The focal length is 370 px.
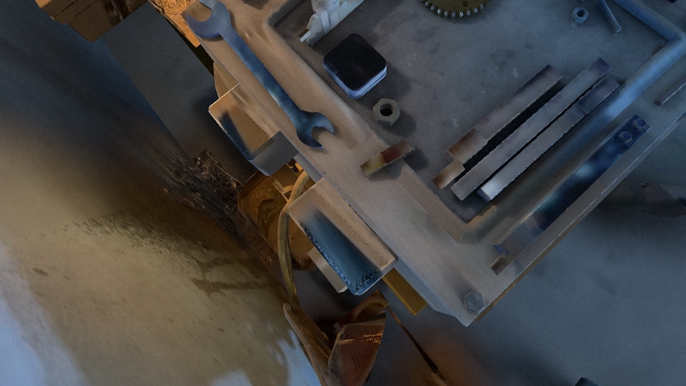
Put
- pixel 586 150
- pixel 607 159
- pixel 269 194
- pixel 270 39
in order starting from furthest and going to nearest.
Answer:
pixel 269 194 > pixel 270 39 > pixel 586 150 > pixel 607 159

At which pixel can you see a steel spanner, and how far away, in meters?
(305, 119), 0.347 meters

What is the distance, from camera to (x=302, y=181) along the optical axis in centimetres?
73.6

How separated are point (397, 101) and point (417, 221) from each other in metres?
0.116

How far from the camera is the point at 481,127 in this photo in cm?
31.8

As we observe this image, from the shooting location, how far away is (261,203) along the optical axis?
120.1 centimetres

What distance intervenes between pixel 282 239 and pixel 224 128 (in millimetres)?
607

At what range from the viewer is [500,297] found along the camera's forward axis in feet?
1.012

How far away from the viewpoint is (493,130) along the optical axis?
1.040 feet

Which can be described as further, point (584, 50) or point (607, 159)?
point (584, 50)

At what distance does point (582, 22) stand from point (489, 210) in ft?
0.680

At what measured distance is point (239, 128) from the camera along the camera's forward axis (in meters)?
0.380

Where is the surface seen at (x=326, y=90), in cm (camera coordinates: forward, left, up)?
(35.0, 1.6, 9.9)

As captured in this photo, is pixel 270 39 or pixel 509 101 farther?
pixel 270 39

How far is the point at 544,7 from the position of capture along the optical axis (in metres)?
0.353

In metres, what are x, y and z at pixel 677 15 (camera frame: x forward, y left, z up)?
(0.339, -0.317, 0.168)

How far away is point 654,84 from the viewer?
0.329 meters

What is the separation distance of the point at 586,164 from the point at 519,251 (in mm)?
94
